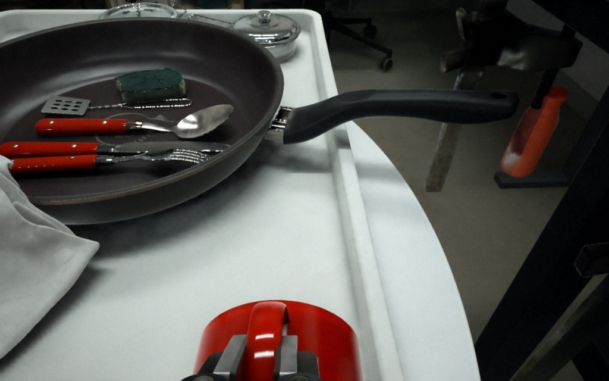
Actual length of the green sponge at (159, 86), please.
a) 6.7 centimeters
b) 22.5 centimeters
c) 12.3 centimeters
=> a) 6.7 centimeters
